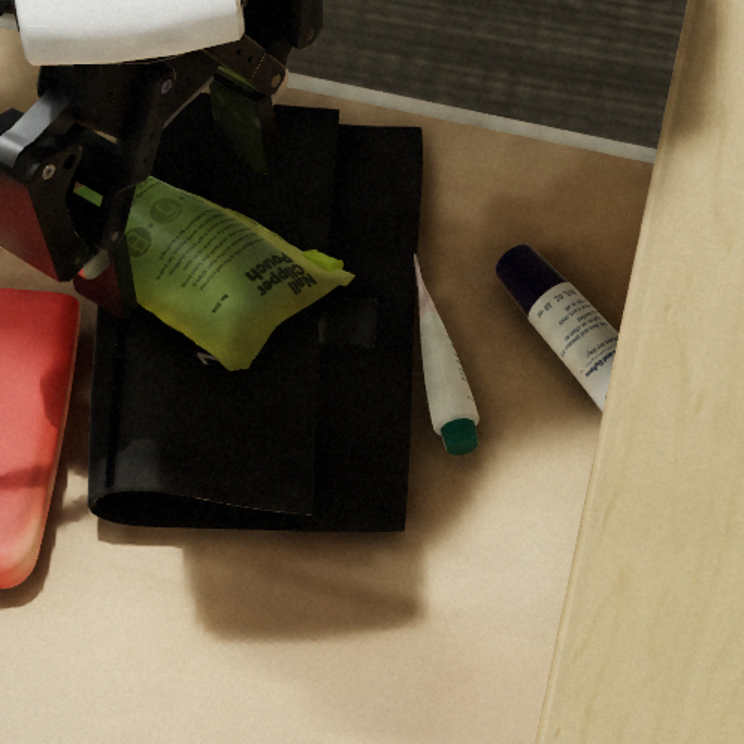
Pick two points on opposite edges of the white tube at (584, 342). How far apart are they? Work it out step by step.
Physical size ≈ 2.0 cm
Endpoints: (562, 361), (609, 323)
Size in the image = sqrt((609 - 562)^2 + (361 - 323)^2) = 60 px
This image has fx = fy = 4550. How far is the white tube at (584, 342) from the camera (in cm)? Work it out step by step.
Depth = focal length * physical size / size in the image = 4550 * 2.0 / 60 = 151.7 cm
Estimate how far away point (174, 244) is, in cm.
149.5
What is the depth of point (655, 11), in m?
2.480
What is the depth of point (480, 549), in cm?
147.9
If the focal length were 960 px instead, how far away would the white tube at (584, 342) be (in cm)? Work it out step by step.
Depth = focal length * physical size / size in the image = 960 * 2.0 / 60 = 32.0 cm
